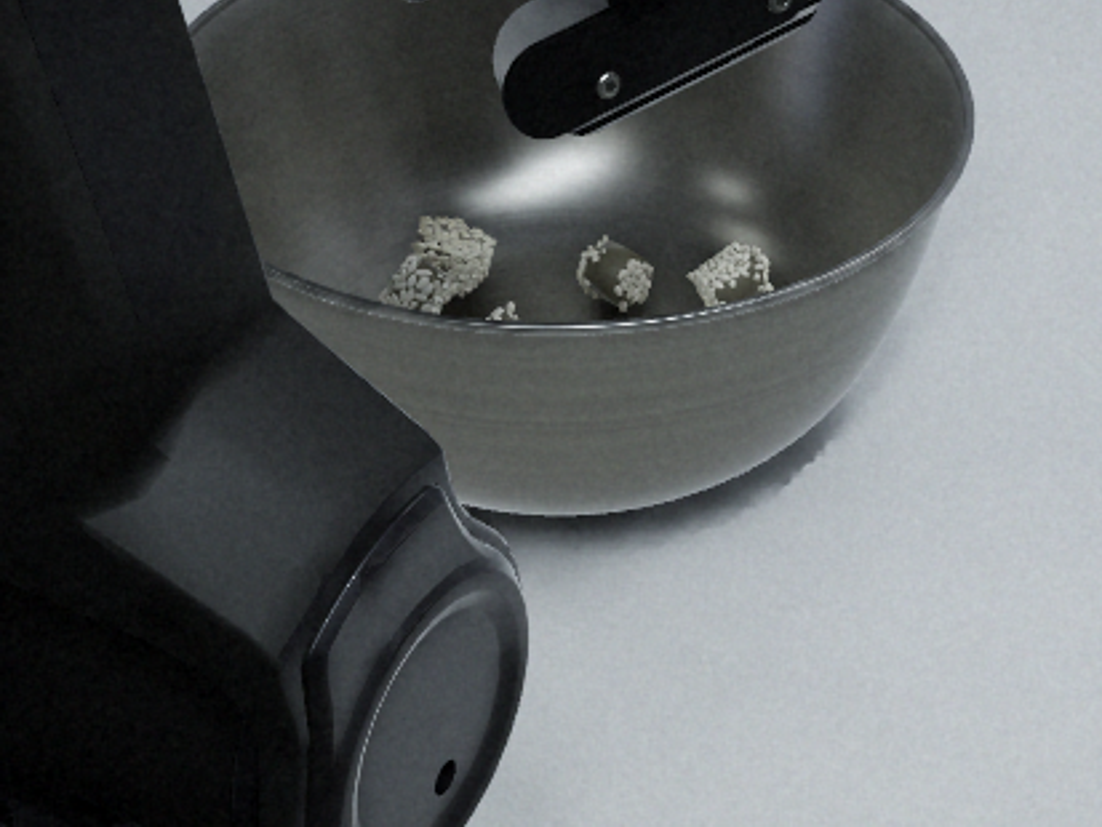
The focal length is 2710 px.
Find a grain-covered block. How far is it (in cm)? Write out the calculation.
Pixel: (444, 233)
Endpoints: (423, 216), (483, 277)
Size in the image = √((483 - 423)² + (277 - 216)²) = 86 px
Physical size ≈ 2.5 cm
Depth = focal length · physical size / size in the image = 2710 · 2.5 / 86 = 78.8 cm
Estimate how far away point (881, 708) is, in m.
0.661
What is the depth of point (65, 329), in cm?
33.9
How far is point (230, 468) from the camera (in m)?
0.363
